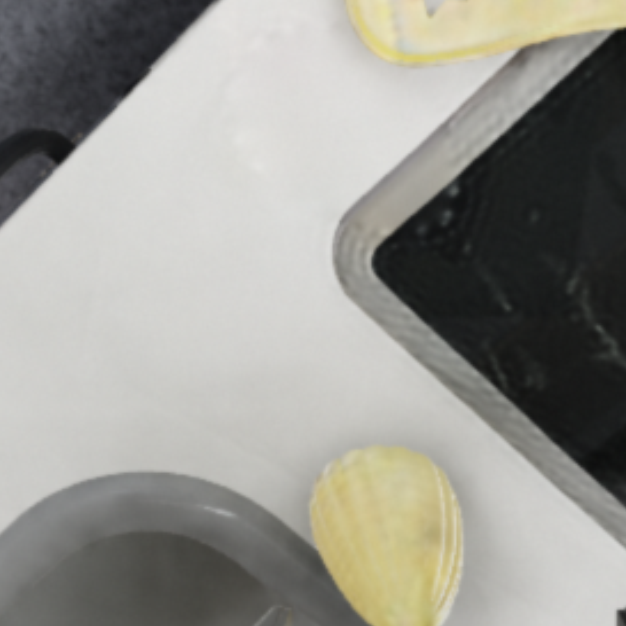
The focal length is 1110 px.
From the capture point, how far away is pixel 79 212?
21.3 centimetres

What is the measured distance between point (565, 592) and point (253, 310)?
9.5cm

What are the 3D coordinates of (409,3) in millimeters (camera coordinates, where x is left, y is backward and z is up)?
(-16, -184, 53)

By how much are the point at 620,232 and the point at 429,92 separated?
44 mm

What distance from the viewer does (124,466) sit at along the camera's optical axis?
0.24m

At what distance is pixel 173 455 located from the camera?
0.775ft

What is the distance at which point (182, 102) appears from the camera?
0.20 m

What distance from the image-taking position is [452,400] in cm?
22.5

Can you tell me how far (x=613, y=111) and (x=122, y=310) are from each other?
0.333 ft

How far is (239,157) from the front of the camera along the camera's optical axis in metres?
0.20

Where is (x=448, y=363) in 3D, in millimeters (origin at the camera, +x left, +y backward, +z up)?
(-27, -216, -10)

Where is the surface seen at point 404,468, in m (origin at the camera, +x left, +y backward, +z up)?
(-0.019, -0.224, -0.031)

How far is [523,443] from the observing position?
22.3 centimetres

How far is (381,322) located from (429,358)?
0.040ft

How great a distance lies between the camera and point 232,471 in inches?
9.33

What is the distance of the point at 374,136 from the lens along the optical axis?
7.90 inches

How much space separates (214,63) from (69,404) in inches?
3.09
